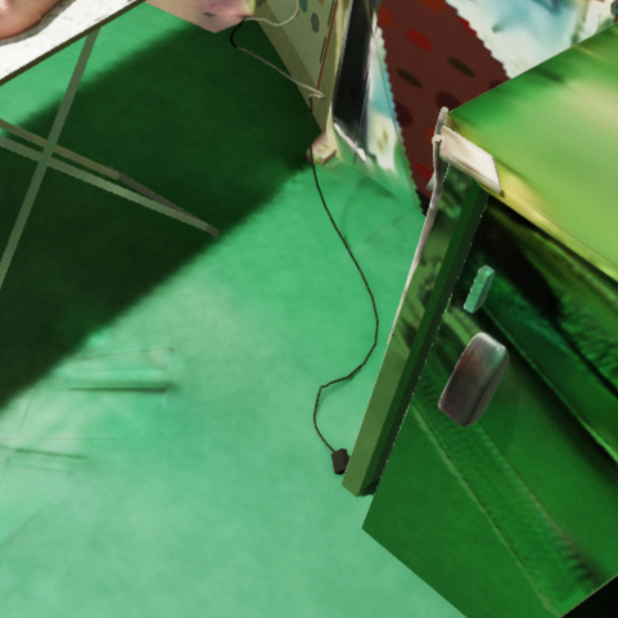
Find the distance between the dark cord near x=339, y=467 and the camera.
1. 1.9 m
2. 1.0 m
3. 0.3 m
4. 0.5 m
1. 1.9 m

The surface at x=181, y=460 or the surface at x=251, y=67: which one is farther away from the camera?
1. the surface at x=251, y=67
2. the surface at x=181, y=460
1. the surface at x=251, y=67

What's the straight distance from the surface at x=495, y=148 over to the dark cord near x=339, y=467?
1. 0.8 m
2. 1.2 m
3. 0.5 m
1. 0.8 m

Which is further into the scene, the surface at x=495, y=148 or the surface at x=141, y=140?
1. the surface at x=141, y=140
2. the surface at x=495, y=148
1. the surface at x=141, y=140

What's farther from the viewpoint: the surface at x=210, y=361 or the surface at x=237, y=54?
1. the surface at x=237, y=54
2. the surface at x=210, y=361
1. the surface at x=237, y=54

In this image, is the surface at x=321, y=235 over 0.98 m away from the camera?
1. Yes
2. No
1. Yes

